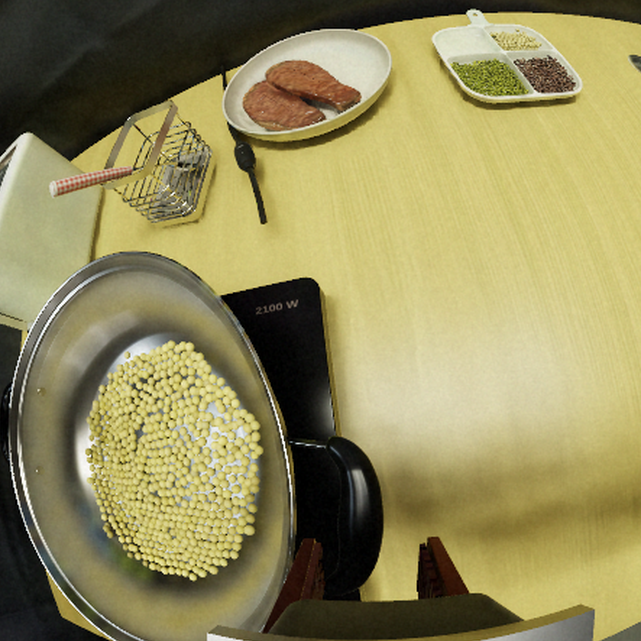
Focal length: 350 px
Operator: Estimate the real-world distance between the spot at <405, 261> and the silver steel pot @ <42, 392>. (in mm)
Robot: 344mm
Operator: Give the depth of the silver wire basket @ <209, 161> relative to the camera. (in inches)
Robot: 14.4in
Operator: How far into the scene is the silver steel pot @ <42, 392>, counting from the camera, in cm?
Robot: 24.3cm
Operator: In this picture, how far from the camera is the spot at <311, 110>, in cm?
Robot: 34.3cm
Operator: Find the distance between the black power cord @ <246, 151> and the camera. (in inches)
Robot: 12.8in
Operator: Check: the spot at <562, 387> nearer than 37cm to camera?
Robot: yes
